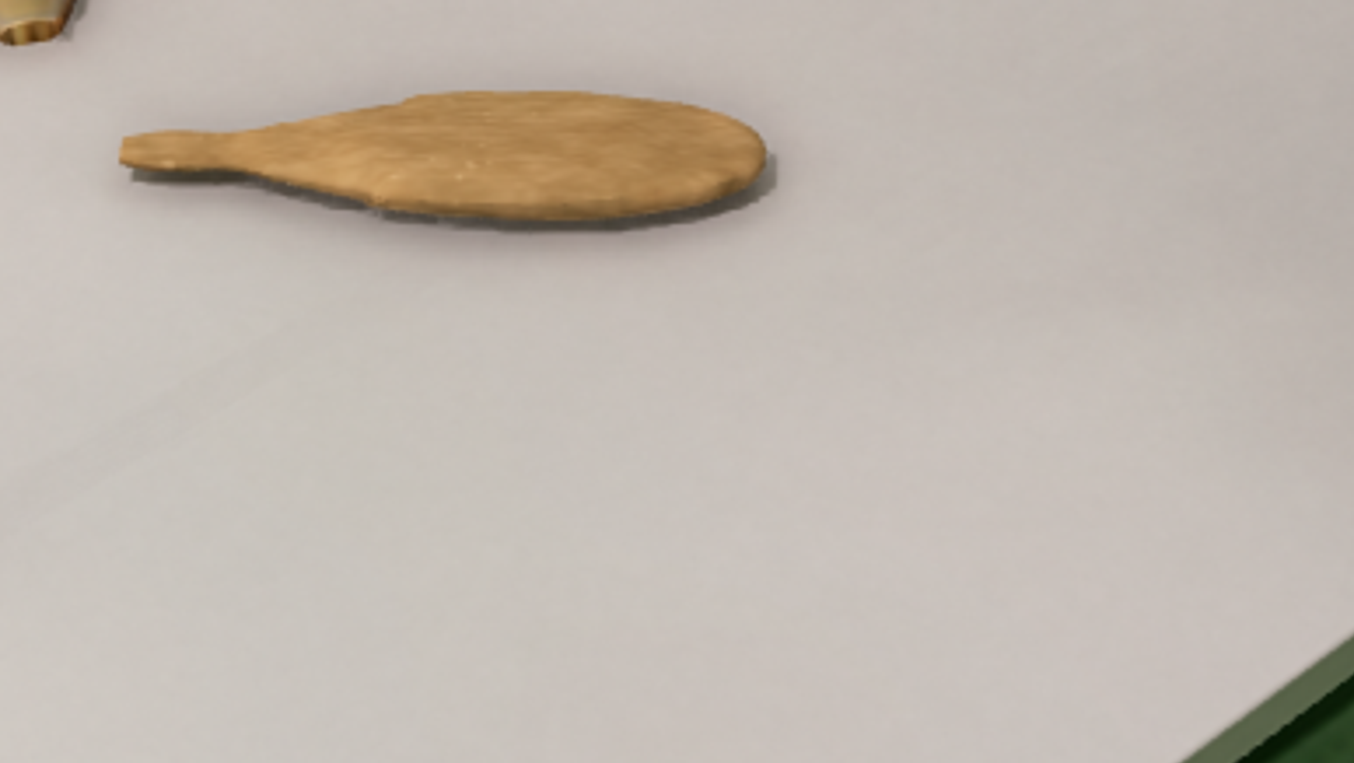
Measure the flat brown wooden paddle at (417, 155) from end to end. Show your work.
Real size: about 10.9 cm
Edge pixels: (118, 155), (766, 155)
Size in pixels = 766 - 118 = 648 px
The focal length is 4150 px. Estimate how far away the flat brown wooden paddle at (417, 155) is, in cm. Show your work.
Depth = focal length * real size / size in pixels = 4150 * 10.9 / 648 = 69.8 cm
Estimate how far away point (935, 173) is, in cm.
69.3
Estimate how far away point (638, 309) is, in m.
0.675
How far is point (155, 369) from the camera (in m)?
0.673
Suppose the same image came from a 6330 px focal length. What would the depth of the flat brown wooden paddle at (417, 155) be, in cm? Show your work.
Depth = focal length * real size / size in pixels = 6330 * 10.9 / 648 = 106.5 cm
